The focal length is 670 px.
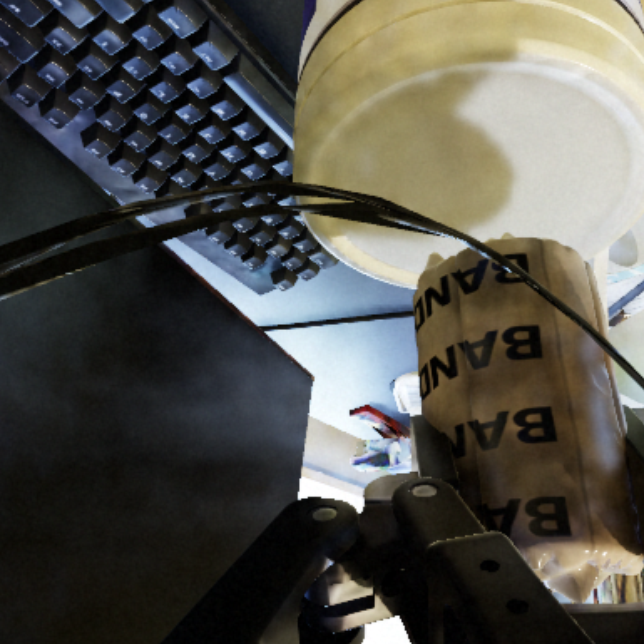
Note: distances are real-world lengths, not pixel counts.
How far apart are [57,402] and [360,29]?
0.818 ft

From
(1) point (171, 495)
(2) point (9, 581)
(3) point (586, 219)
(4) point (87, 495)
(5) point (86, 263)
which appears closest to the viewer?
(5) point (86, 263)

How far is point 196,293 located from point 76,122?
123mm

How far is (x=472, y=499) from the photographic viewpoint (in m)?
0.134

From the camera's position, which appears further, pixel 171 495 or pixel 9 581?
pixel 171 495

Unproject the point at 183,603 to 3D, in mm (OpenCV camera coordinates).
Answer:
(-84, 172, 401)

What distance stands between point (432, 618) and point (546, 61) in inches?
4.78

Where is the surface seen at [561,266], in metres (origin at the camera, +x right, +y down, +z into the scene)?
(0.055, -0.013, 0.152)

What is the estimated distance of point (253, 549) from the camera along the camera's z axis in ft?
0.346

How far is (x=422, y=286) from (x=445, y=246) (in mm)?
55

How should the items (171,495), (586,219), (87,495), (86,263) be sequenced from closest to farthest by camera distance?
1. (86,263)
2. (586,219)
3. (87,495)
4. (171,495)

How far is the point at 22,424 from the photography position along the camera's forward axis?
0.322 m

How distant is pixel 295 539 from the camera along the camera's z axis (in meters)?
0.107

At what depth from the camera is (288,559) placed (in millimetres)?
102

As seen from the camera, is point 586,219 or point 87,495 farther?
point 87,495

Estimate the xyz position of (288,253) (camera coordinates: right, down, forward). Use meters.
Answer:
(-0.025, -0.052, 0.530)

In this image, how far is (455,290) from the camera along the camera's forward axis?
157 mm

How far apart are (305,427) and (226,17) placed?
31.6 centimetres

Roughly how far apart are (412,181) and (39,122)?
318 millimetres

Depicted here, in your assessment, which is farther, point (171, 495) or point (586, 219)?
point (171, 495)

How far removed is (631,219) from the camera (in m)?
0.197

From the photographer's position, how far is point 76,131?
1.431 feet

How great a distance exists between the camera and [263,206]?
0.357 ft
